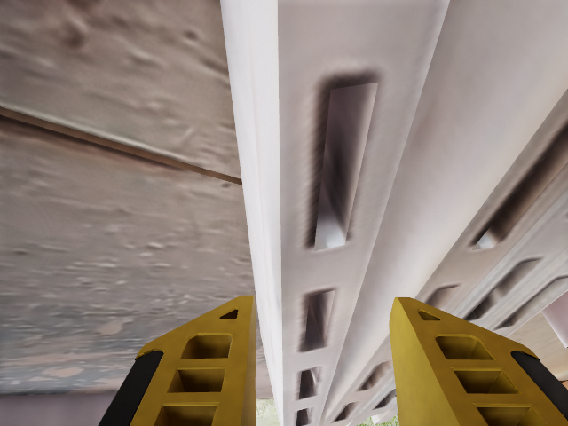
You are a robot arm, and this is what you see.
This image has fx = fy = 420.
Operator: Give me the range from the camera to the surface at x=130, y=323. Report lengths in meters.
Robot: 0.271 meters.
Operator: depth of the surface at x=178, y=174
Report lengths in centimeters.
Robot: 17.8 centimeters.
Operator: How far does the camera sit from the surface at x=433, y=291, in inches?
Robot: 5.2 inches.
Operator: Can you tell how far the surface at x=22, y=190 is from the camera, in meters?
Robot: 0.165 meters.
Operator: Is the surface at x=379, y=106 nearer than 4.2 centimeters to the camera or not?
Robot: No.
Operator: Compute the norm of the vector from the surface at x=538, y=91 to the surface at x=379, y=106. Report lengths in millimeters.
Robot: 36 millimeters.
